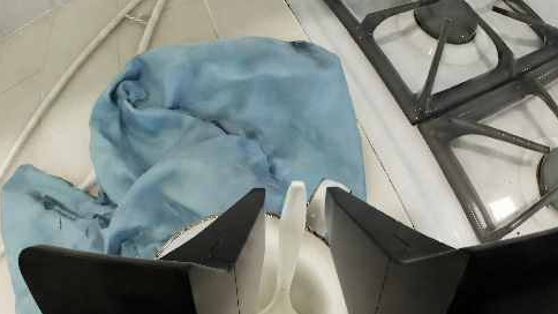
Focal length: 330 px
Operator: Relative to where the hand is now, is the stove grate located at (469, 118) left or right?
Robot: Right
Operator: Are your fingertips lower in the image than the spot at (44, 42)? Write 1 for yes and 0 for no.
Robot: 1
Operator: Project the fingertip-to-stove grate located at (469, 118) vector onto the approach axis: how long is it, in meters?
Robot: 0.147 m
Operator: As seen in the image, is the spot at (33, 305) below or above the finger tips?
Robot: Below
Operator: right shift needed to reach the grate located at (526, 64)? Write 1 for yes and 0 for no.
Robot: 1
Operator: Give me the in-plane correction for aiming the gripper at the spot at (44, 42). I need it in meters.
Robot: Left by 0.325 m; up by 0.064 m
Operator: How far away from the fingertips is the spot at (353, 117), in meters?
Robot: 0.126 m
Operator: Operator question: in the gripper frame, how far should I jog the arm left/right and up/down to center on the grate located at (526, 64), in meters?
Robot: Right by 0.263 m; up by 0.043 m
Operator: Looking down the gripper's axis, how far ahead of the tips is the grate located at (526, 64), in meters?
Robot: 0.179 m
